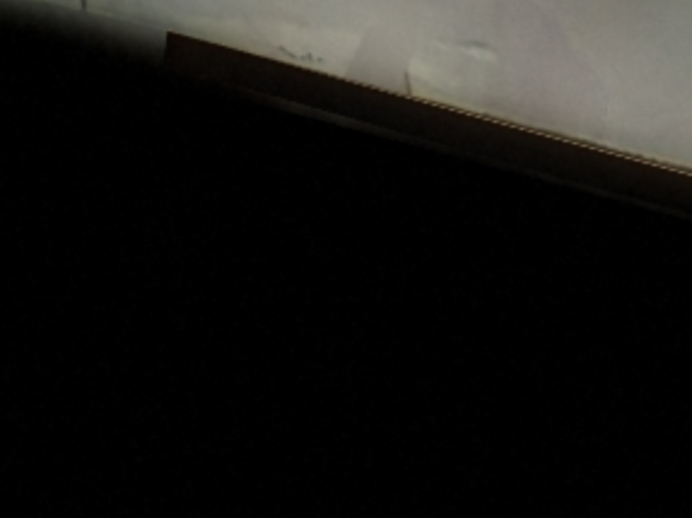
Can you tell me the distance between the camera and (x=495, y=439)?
2.617 m

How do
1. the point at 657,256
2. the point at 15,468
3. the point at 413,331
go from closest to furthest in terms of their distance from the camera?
the point at 657,256 < the point at 413,331 < the point at 15,468

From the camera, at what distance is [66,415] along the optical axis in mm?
2930

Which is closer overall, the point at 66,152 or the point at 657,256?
the point at 657,256

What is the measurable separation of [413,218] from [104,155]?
336 millimetres

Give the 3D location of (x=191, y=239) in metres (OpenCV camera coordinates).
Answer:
(-0.144, -0.018, 2.688)

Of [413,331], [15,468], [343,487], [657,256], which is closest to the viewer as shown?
[657,256]

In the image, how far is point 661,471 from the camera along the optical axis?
99.48 inches

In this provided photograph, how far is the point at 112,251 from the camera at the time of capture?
275.7 centimetres

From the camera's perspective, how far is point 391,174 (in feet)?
8.223

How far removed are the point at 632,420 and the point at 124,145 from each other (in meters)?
0.542

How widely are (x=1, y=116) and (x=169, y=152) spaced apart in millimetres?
195

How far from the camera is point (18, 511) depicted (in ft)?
10.047

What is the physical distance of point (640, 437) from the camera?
251.9 cm

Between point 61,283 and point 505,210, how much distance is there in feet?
1.822

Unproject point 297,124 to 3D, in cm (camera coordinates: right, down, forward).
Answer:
(-4.3, -11.9, 253.4)

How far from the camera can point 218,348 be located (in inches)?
108.30

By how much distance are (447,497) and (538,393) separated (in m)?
0.189

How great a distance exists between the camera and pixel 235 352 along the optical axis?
2.742 metres

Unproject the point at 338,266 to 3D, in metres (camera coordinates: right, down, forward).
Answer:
(-0.007, 0.007, 2.603)

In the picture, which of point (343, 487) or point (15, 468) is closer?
point (343, 487)

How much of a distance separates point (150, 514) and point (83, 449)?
0.096m

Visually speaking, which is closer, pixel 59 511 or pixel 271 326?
pixel 271 326
